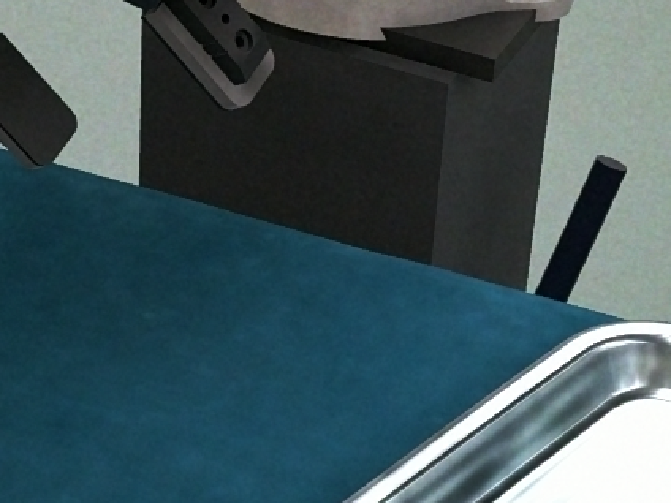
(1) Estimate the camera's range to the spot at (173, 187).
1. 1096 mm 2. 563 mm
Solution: 1.
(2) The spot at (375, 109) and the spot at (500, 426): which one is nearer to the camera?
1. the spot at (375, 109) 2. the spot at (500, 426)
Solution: 2.
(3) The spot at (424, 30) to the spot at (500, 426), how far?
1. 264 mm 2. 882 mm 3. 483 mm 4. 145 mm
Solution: 1.
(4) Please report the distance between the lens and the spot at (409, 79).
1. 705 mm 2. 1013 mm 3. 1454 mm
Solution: 2.
